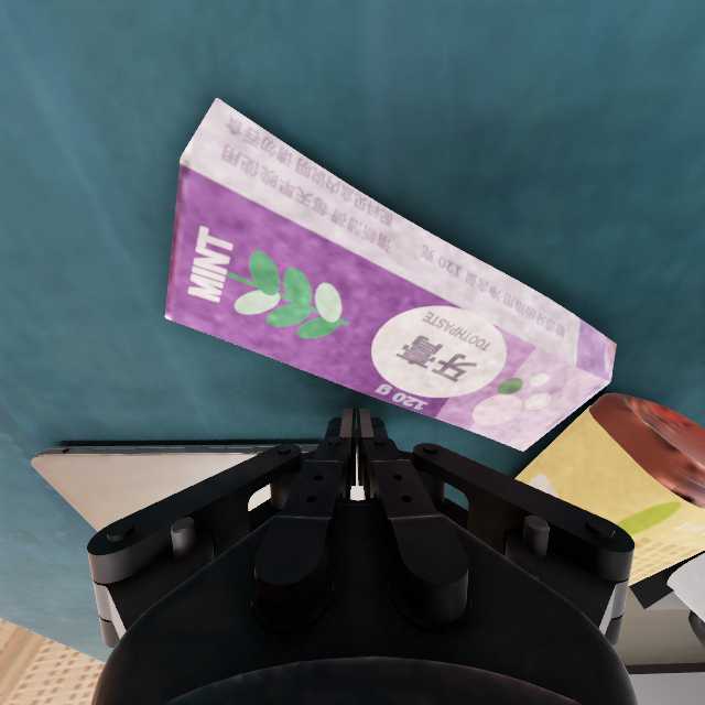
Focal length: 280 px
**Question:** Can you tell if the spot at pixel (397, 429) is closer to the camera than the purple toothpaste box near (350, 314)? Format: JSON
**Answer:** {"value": false}

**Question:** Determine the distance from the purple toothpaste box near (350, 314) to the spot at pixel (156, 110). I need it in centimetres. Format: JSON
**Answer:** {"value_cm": 9.0}

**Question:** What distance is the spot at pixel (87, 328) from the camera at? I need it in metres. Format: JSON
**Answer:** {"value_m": 0.133}

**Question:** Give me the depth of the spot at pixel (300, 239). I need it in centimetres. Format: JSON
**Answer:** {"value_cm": 8.9}

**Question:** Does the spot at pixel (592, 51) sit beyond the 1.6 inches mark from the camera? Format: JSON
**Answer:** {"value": true}

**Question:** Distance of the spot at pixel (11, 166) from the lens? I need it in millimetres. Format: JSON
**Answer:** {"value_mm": 98}

